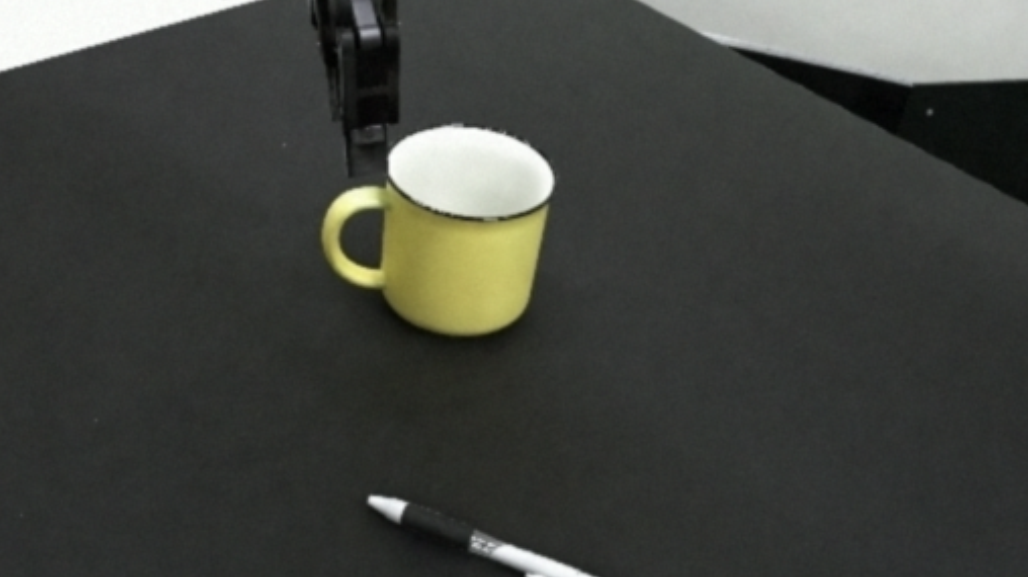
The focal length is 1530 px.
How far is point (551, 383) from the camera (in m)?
0.823
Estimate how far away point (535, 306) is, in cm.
88.0
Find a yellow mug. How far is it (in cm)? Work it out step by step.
Location: (466, 197)
Edges: (338, 197), (538, 249)
Span in pixels = √((538 − 338)² + (249 − 197)²) = 207 px
True span ≈ 11.2 cm
Distance from the camera = focal length × true span / span in pixels = 1530 × 11.2 / 207 = 82.8 cm
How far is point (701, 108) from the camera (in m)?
1.101
